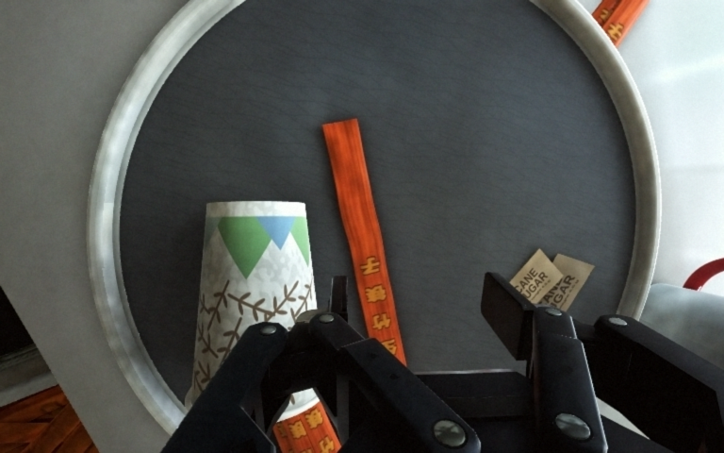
1. the depth at the beige sugar packet located at column 558, row 293? Report lengths in inches. Roughly is fine.
About 12 in.
2. distance the beige sugar packet located at column 558, row 293 and the orange stick packet located at column 363, row 227
Report lengths in inches. Roughly is fine.
About 7 in.
3. Find the real distance, not the image one, between the point at column 242, row 0 and the point at column 37, row 350. Report lengths in inches. Roughly is fine.
About 17 in.
4. Which of these is closer to the viewer: the point at column 37, row 350 or the point at column 82, row 92?
The point at column 82, row 92.
5. Along the viewing direction, how far away is the orange stick packet located at column 363, row 227? Report lengths in inches. Roughly is fine.
About 10 in.
6. the point at column 487, row 74 further from lens than the point at column 242, row 0
(yes/no)
Yes.
7. What is the depth value of the point at column 568, row 294? Report lengths in inches. Roughly is fine.
About 12 in.
